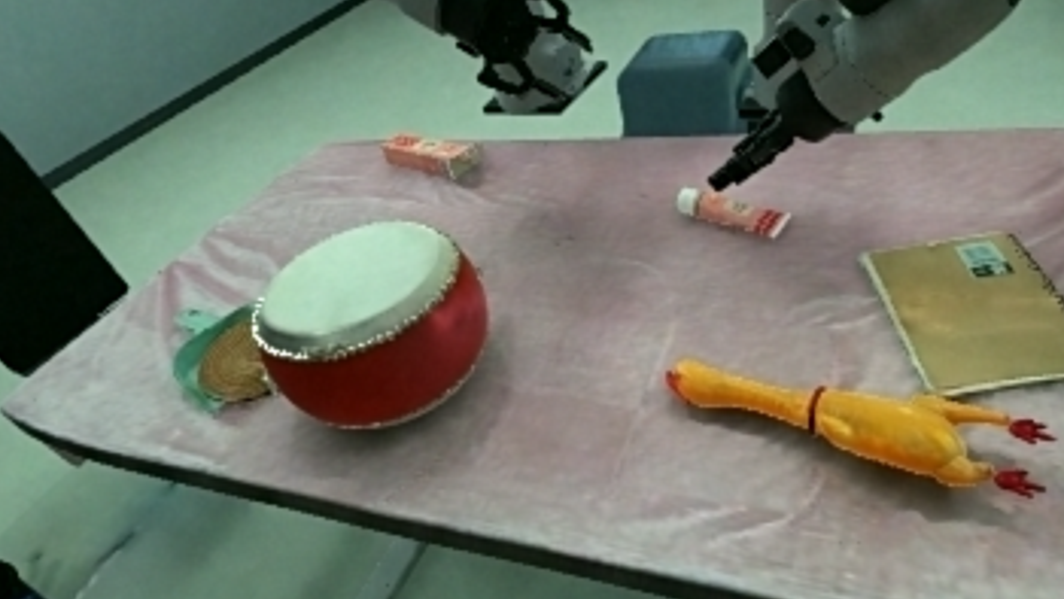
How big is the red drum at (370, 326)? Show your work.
Real size ≈ 22.5 cm
Edges: (258, 355), (485, 298)
Size in the image = √((485 - 258)² + (355 - 298)²) = 234 px
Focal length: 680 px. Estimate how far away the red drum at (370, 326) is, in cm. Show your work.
Distance = focal length × real size / size in the image = 680 × 22.5 / 234 = 65.4 cm
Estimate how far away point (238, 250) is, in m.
1.074
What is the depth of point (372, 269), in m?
0.694
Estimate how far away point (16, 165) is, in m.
1.415
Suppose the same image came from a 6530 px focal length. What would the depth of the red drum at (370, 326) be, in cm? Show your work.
Distance = focal length × real size / size in the image = 6530 × 22.5 / 234 = 627.9 cm
